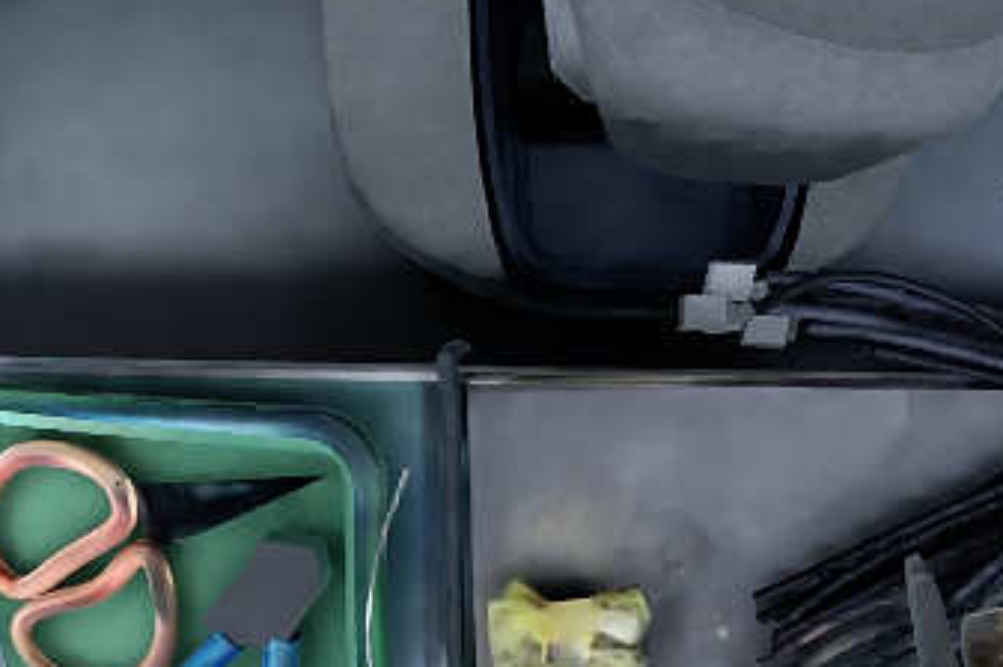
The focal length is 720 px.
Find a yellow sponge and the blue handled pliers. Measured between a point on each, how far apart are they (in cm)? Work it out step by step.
Yellow sponge: pixel (528, 638), depth: about 18.0 cm
Blue handled pliers: pixel (287, 561), depth: about 18.0 cm
Offset across the image: about 6.8 cm
Depth offset = 18.0 - 18.0 = 0.0 cm
Distance = sqrt(offset across the image^2 + depth offset^2) = sqrt(6.8^2 + 0.0^2) = 6.8 cm
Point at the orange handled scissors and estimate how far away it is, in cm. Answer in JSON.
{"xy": [230, 501], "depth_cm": 18.5}
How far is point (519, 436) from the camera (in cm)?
18.9
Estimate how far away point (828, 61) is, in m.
0.20
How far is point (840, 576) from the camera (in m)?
0.19
